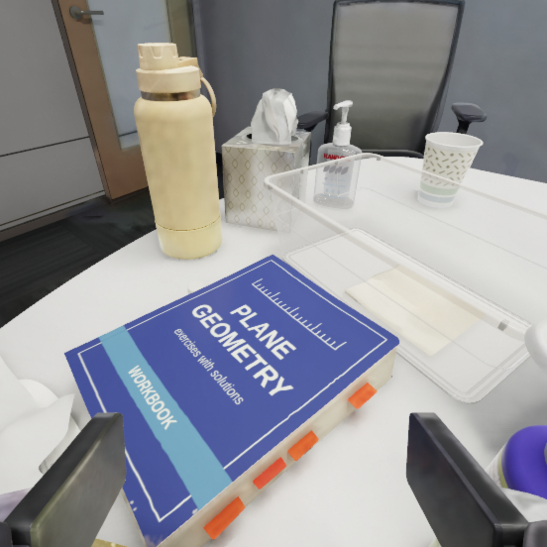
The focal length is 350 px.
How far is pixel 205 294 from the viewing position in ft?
1.20

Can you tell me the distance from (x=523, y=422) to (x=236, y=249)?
14.83 inches

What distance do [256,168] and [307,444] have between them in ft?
1.23

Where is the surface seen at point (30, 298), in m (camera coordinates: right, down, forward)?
(-1.060, 0.108, 1.492)

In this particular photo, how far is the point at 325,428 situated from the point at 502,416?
0.16 m

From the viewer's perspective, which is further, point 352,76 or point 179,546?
point 352,76

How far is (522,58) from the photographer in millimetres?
1405

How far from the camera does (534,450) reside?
143 mm

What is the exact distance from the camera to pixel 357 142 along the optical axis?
1548 millimetres

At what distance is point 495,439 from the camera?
29.4 centimetres

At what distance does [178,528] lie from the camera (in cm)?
20.2

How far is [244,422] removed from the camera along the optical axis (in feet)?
0.82

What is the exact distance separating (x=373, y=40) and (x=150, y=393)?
157.5cm

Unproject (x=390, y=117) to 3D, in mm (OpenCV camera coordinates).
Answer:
(495, -662, 1467)

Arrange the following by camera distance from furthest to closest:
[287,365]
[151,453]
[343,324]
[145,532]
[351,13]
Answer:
[351,13], [343,324], [287,365], [151,453], [145,532]

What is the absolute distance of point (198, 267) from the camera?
47.7 centimetres

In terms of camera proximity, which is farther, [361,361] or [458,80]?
[458,80]
